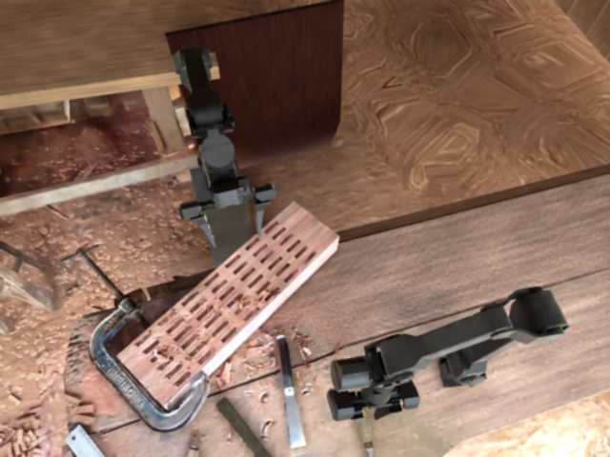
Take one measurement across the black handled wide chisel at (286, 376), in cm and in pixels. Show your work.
Actual size ≈ 24.1 cm
Endpoints: (279, 335), (298, 446)
Size in pixels = √((298 − 279)² + (446 − 335)²) = 113 px
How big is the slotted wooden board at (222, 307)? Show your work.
Actual size ≈ 55.7 cm
Endpoints: (143, 385), (315, 217)
Size in pixels = √((315 − 143)² + (385 − 217)²) = 240 px
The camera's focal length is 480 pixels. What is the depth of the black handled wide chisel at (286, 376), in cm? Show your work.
Depth = focal length × actual size / size in pixels = 480 × 24.1 / 113 = 102.4 cm
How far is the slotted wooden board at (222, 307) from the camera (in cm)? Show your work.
Depth = focal length × actual size / size in pixels = 480 × 55.7 / 240 = 111.4 cm
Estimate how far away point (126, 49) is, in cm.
169.5
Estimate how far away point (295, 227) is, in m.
1.209
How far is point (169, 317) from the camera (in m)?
1.078
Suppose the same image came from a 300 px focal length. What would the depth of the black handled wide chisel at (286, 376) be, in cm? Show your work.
Depth = focal length × actual size / size in pixels = 300 × 24.1 / 113 = 64.0 cm
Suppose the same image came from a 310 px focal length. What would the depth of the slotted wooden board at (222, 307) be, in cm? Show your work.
Depth = focal length × actual size / size in pixels = 310 × 55.7 / 240 = 71.9 cm
